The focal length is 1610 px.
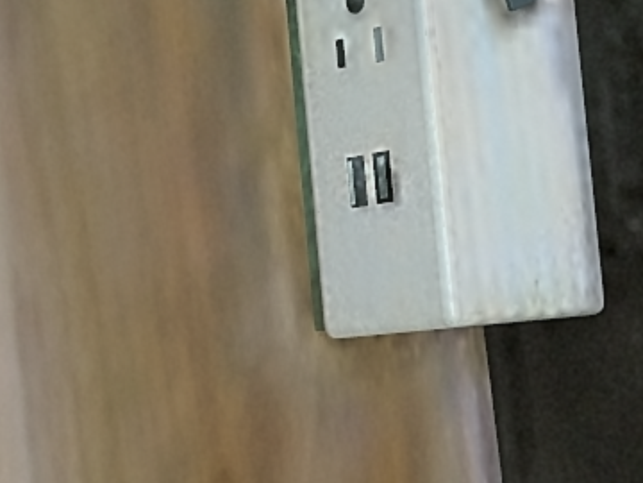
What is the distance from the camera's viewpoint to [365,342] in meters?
0.44

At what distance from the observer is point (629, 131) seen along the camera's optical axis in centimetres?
48.3

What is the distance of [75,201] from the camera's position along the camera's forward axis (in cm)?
37.2

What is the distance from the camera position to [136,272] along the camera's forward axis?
38.3 centimetres

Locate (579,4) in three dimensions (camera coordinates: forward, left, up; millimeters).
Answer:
(494, -80, 73)

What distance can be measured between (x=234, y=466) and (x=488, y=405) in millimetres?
104

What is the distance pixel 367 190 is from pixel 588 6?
0.12 m

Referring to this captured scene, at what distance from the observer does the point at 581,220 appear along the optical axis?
0.44 m

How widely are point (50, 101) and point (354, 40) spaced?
83 mm

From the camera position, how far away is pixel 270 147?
420 mm

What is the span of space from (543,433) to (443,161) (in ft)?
0.47

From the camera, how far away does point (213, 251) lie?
0.40 meters

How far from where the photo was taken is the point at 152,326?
0.39 metres

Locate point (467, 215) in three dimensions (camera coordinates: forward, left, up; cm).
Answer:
(40.1, -3.6, 0.6)
